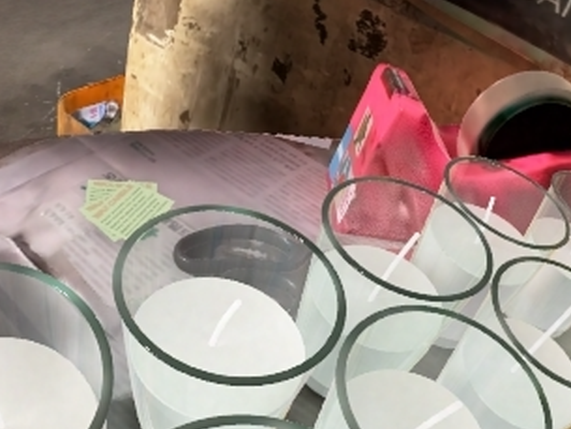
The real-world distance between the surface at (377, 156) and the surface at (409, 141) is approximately 20 millimeters.
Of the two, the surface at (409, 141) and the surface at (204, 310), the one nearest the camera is the surface at (204, 310).
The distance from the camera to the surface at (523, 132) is 293 millimeters.
